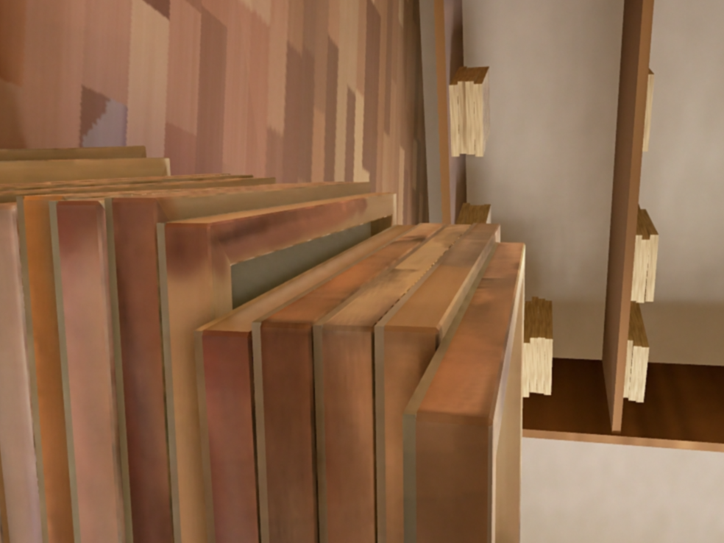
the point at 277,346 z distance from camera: 15.3 cm
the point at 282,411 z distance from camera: 15.6 cm
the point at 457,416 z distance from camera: 10.6 cm
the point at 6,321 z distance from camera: 18.4 cm
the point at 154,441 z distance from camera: 17.5 cm
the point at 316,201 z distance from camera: 27.0 cm
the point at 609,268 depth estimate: 188.3 cm
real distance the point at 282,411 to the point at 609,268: 185.6 cm
